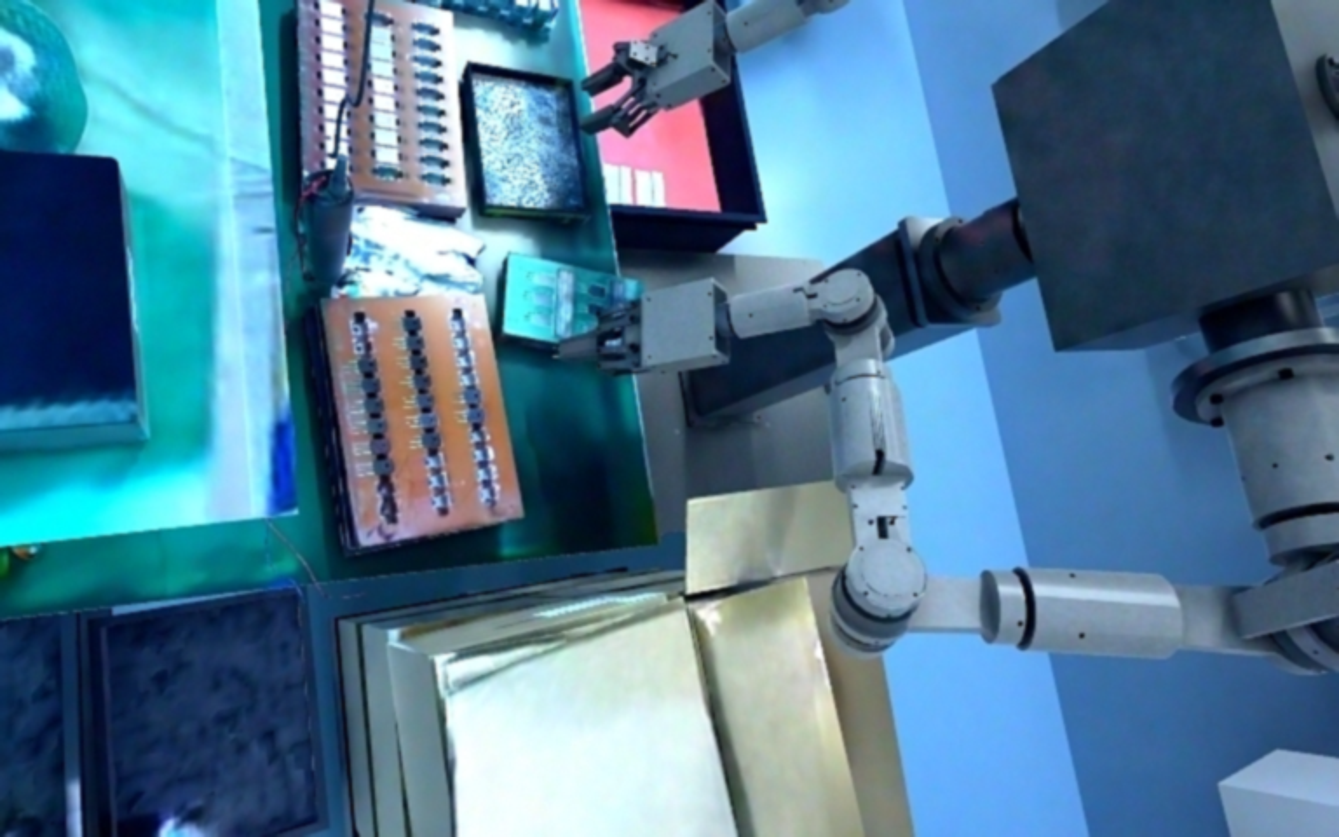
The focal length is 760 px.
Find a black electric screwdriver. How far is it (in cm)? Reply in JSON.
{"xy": [326, 215], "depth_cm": 70.0}
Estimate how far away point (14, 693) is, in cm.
103.1
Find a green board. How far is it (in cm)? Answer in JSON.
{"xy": [513, 281], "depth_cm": 99.5}
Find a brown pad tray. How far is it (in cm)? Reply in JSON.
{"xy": [426, 34], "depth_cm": 100.1}
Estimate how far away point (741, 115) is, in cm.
156.1
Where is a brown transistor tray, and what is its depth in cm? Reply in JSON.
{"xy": [433, 476], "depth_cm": 88.2}
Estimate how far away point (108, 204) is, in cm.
53.6
